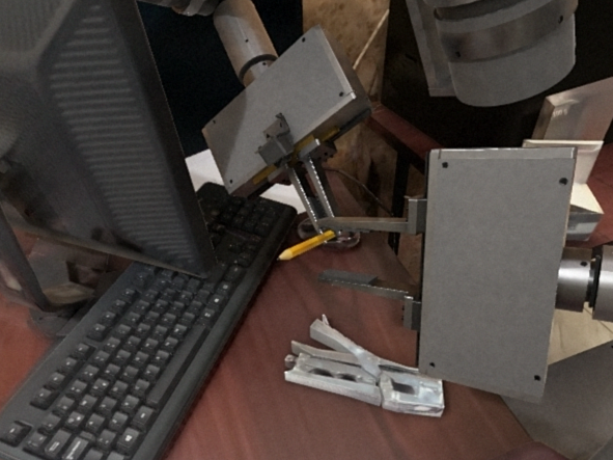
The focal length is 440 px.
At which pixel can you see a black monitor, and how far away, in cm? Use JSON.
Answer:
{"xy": [32, 132], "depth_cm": 39.1}

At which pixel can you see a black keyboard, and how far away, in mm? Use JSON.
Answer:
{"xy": [115, 375], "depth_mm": 443}

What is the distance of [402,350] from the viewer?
0.497m

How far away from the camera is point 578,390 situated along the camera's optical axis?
0.805 m

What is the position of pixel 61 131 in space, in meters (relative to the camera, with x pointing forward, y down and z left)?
(0.377, -0.081, 0.208)

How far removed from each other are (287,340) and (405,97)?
2.050 feet

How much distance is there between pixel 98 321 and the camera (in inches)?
19.58

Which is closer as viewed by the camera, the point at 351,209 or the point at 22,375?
the point at 22,375

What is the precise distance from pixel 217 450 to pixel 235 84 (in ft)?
1.796

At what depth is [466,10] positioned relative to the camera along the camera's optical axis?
0.273 metres

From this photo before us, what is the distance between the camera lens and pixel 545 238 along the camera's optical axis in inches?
10.47

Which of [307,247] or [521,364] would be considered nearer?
[521,364]

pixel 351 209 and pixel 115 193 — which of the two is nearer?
pixel 115 193

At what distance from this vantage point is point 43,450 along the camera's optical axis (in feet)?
1.265

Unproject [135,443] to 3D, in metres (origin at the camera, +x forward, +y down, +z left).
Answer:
(0.395, 0.204, 0.162)

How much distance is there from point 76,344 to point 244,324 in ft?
0.619

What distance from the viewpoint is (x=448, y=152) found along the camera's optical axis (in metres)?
0.289

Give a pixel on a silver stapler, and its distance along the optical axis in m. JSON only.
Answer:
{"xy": [394, 381], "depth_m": 0.443}

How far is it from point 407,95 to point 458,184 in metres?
0.689

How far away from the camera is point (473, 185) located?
283 mm
